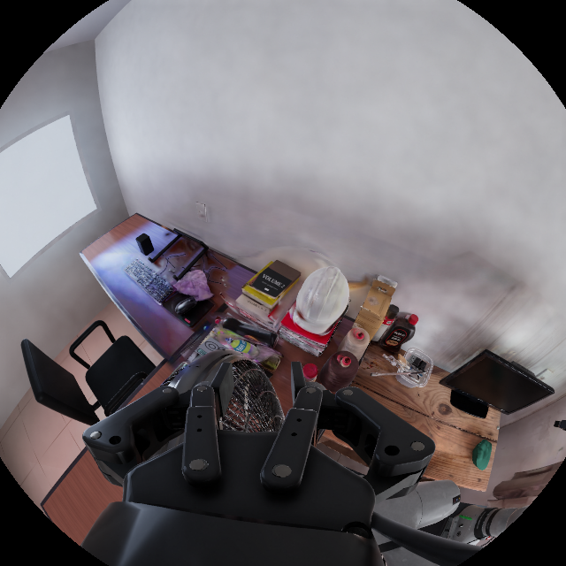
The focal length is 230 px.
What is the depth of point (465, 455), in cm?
61.6
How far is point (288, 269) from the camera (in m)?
1.104
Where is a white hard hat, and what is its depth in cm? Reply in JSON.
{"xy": [326, 301], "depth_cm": 79.2}
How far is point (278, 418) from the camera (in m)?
0.357
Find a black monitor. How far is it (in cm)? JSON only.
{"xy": [499, 381], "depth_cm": 60.1}
